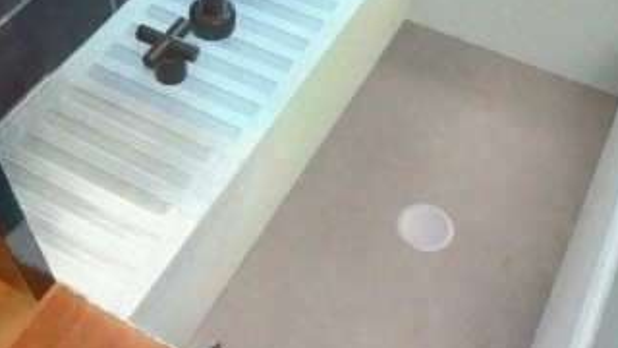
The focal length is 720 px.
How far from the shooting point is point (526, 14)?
1.652ft

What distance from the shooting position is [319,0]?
41.9 cm

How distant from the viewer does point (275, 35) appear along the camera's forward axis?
40.0 cm

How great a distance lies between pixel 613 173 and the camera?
15.87 inches

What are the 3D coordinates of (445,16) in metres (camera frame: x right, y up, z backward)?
(0.097, 0.114, -0.534)

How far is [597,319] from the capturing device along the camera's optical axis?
12.21 inches

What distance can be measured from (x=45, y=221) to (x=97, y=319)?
0.057 m

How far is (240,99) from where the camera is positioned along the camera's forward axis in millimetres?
369

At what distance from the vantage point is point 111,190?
1.082 feet

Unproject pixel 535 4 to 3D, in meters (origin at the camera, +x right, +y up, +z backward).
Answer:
(0.148, 0.112, -0.495)

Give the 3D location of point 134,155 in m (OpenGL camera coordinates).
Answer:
(-0.085, 0.009, -0.343)

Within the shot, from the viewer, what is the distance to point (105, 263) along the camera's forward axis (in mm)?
307

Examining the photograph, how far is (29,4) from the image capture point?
1.085 ft
